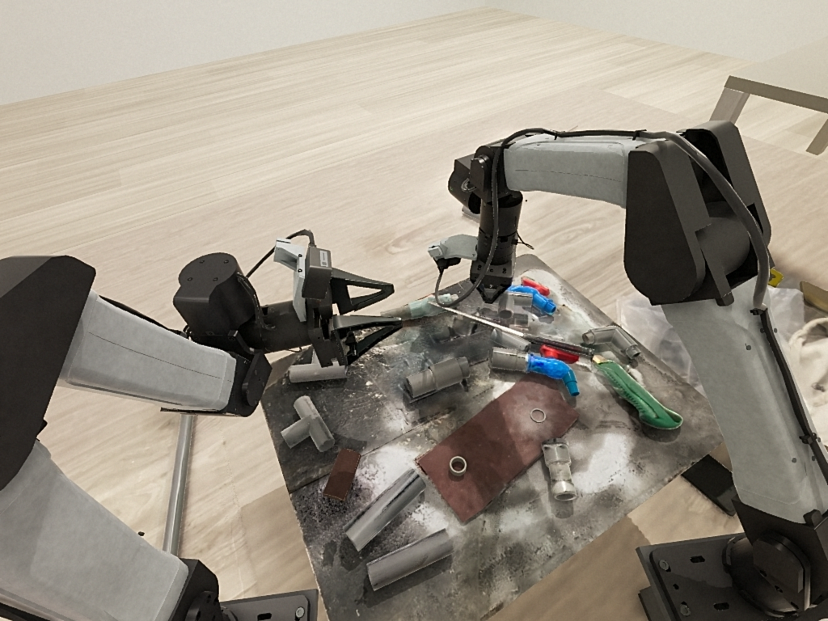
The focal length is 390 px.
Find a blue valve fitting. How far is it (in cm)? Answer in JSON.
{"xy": [556, 366], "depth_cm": 58.6}
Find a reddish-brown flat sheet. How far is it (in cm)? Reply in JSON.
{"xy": [494, 439], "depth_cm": 54.4}
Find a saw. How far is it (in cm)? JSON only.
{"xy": [580, 350], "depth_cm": 62.0}
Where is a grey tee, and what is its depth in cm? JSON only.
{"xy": [506, 303], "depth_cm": 66.0}
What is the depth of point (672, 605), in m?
0.394
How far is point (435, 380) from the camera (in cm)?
58.1
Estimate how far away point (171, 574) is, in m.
0.301
